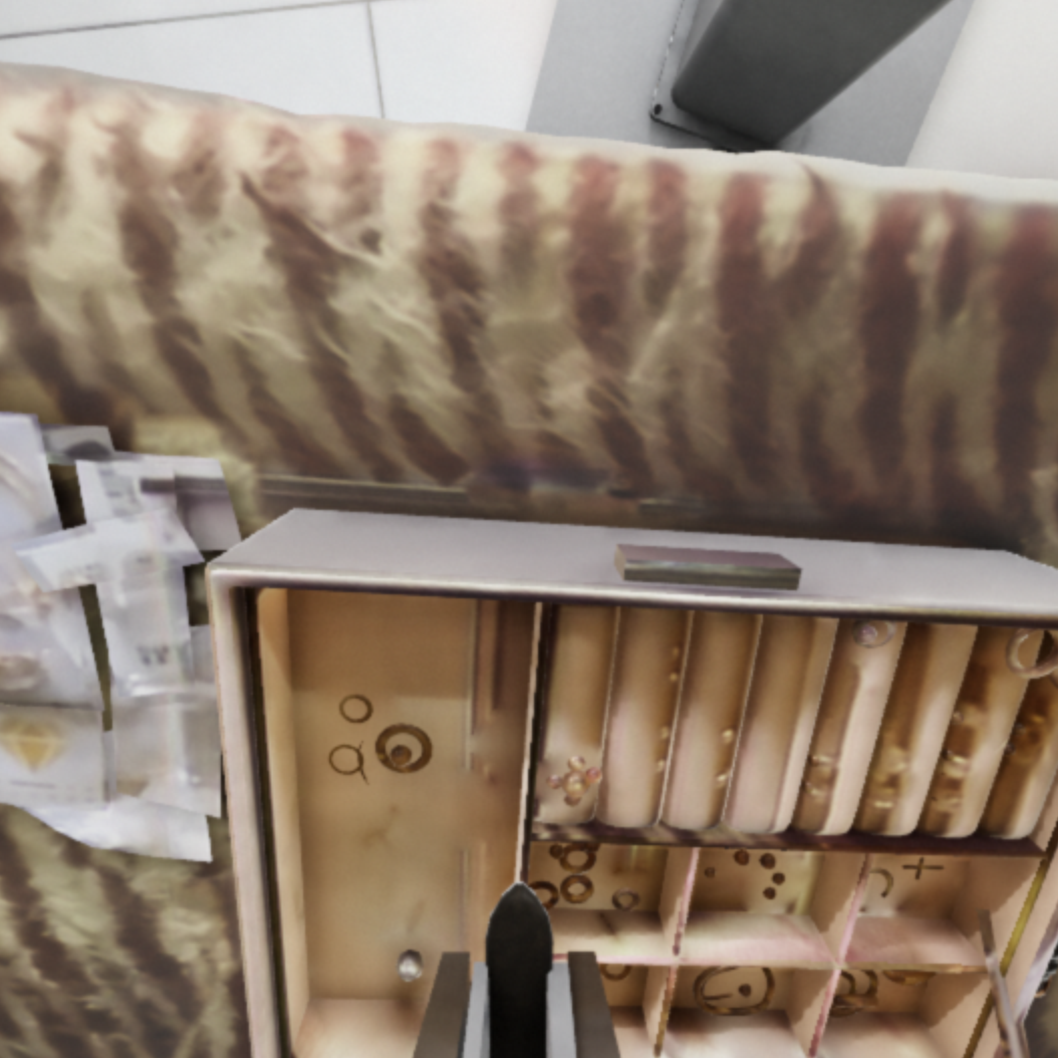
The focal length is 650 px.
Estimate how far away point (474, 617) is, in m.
0.154
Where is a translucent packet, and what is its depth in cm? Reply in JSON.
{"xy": [143, 643], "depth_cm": 17.9}
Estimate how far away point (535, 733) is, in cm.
14.3
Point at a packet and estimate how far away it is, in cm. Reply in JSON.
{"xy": [203, 484], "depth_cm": 16.9}
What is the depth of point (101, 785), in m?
0.196
